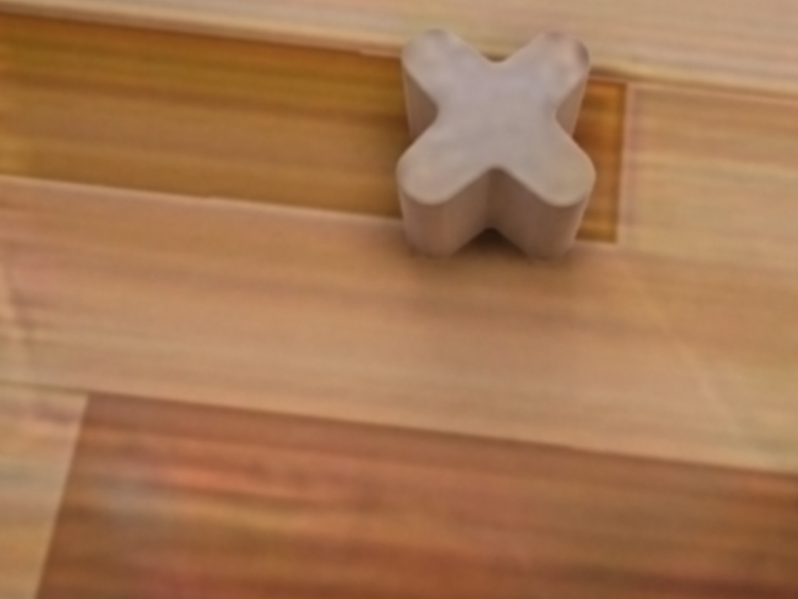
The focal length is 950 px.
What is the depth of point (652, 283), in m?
0.143
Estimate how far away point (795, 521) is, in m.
0.131
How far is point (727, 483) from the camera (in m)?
0.133
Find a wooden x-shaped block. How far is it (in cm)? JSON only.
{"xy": [466, 152], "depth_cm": 12.2}
